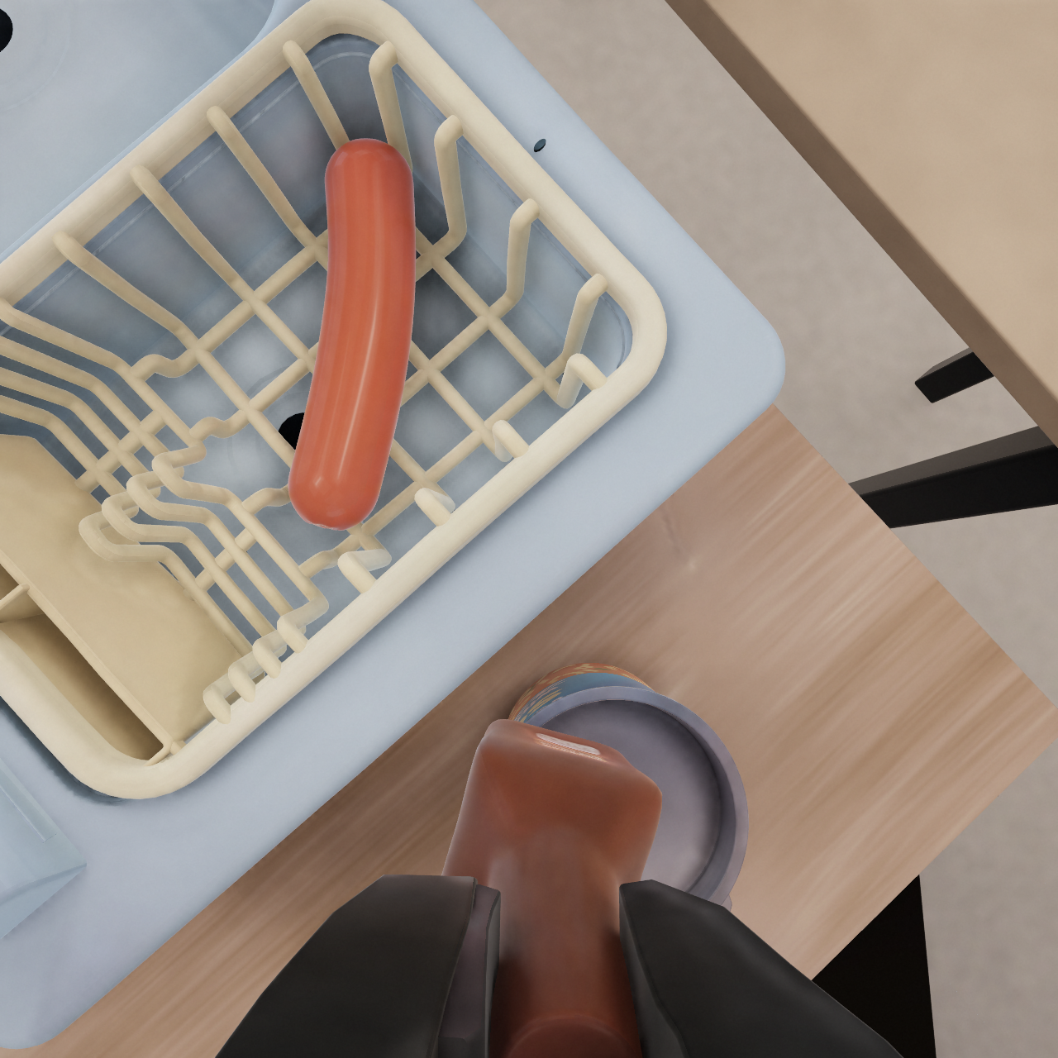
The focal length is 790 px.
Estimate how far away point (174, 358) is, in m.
0.257
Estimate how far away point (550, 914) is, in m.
0.091
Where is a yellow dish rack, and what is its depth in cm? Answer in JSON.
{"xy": [165, 658], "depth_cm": 20.6}
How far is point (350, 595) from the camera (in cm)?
25.2
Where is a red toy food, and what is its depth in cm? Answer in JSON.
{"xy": [378, 325], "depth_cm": 22.4}
